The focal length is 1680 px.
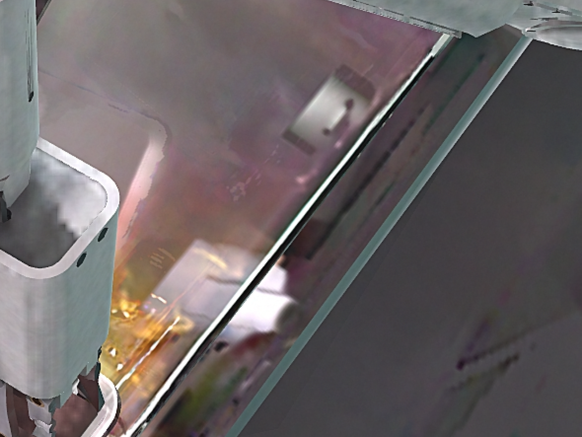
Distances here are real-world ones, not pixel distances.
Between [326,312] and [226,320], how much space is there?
820mm

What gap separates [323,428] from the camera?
1.638 m

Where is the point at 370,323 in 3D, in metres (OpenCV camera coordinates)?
(0.080, 0.106, 1.706)

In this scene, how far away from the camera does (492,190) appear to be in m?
1.818

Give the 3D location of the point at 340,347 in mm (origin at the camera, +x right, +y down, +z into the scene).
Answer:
(50, 129, 1685)

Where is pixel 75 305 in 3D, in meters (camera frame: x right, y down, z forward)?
(-0.067, 0.027, 0.523)

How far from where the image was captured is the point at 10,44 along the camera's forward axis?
0.443 m

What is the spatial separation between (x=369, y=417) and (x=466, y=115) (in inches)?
12.70

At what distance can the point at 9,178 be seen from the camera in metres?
0.496

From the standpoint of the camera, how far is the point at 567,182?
72.69 inches

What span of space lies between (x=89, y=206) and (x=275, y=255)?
13.96 inches

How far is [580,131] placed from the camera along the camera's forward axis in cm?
188.4

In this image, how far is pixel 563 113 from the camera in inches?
74.45

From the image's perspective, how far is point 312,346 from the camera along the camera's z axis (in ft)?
5.507

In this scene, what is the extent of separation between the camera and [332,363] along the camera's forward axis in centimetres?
167.5

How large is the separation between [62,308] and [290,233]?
36.1 centimetres
